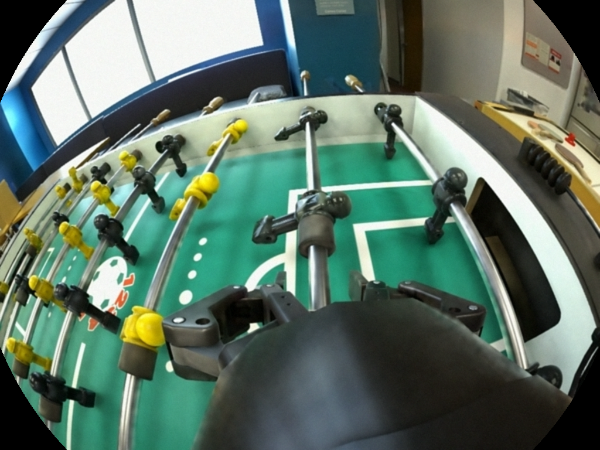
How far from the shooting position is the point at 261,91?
1235mm

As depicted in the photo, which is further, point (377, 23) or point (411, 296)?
point (377, 23)

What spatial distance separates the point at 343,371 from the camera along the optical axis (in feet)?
0.072

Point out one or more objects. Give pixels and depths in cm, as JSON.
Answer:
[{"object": "foosball rod", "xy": [147, 319], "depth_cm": 12.9}, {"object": "yellow midfield rod", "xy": [129, 162], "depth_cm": 41.6}, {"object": "yellow goalie rod", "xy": [64, 192], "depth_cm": 47.7}, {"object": "black midfield rod", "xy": [77, 302], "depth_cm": 16.0}]

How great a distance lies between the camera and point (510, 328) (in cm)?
9.8

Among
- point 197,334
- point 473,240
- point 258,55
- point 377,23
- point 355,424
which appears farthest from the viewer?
point 258,55

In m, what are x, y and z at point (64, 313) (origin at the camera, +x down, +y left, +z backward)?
(0.175, 0.464, -0.235)

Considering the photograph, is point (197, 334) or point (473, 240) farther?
point (473, 240)

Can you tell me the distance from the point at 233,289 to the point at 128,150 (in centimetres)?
57.9

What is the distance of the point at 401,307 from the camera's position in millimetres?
36

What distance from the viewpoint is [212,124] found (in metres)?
0.419

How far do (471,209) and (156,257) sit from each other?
502 mm

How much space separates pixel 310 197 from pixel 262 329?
0.481ft

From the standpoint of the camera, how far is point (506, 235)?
26.3cm

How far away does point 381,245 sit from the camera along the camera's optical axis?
0.267 metres

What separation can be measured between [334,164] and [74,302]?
0.464 meters

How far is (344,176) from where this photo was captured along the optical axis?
373mm

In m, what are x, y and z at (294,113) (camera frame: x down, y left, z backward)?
(-0.223, 0.011, -0.408)
